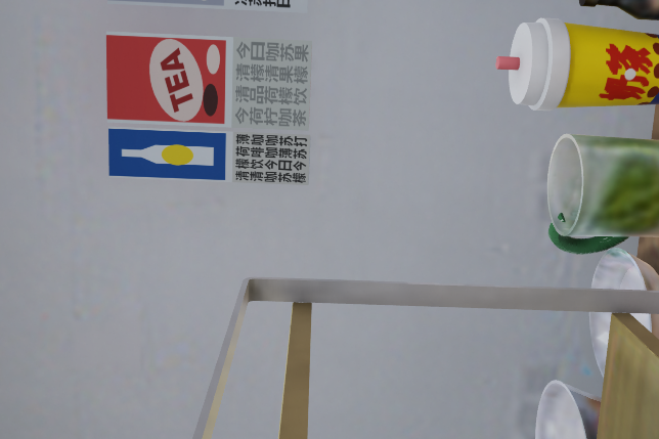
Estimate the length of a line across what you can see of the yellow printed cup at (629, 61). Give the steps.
True size: about 6.6 cm
Edges: (625, 105), (632, 31)
Size in pixels = sqrt((632 - 625)^2 + (105 - 31)^2) = 74 px
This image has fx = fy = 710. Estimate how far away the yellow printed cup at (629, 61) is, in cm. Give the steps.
Distance from the camera = focal length * true size / size in pixels = 710 * 6.6 / 74 = 63.3 cm
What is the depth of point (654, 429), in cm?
33.3
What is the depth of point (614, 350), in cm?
37.9
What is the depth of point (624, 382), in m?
0.366
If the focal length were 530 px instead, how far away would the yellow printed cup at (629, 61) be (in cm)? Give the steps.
Distance from the camera = focal length * true size / size in pixels = 530 * 6.6 / 74 = 47.3 cm
